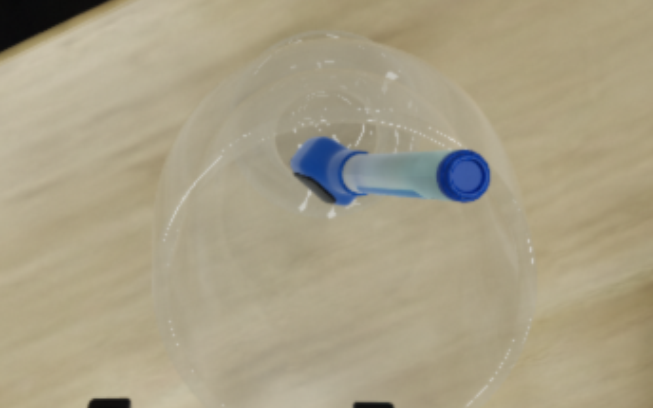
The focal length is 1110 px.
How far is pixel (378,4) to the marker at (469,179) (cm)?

around 15.3 cm

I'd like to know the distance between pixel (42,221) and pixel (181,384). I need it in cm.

around 7.5 cm

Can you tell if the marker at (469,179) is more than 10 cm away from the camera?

yes

